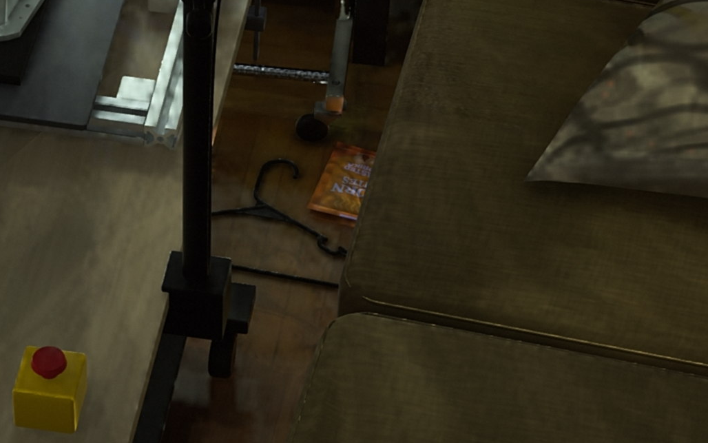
Camera-to-hanger at column 267, row 212 range? Answer in a sentence. Seen from the camera, the hanger at column 267, row 212 lies at a depth of 4.43 m.
What's the depth of the patterned throw pillow at column 671, row 131 in this frame? Answer in a sentence. The scene depth at the patterned throw pillow at column 671, row 131 is 3.74 m.
At what distance from the camera does the surface at column 613, row 314 appear? Answer in a sentence. The distance from the camera to the surface at column 613, row 314 is 3.71 m.
Work out how far the hanger at column 267, row 212 is from the patterned throw pillow at column 671, row 131. Answer in a sentence. Between the hanger at column 267, row 212 and the patterned throw pillow at column 671, row 131, the distance is 0.87 m.
How far away does the surface at column 340, row 420 sit from the point where this was shot? Answer in a sentence. From where the picture was taken, the surface at column 340, row 420 is about 3.58 m away.
How far is the surface at column 554, row 296 from where the picture was taken? Answer in a sentence. Relative to the camera, the surface at column 554, row 296 sits at a depth of 3.72 m.
How far away does the surface at column 125, row 377 sit from the point where this was shot? Answer in a sentence. The surface at column 125, row 377 lies at roughly 3.25 m from the camera.
Estimate the true distance between the surface at column 125, row 377 and the surface at column 635, row 302. Answer in a sentence. The surface at column 125, row 377 and the surface at column 635, row 302 sit about 0.76 m from each other.
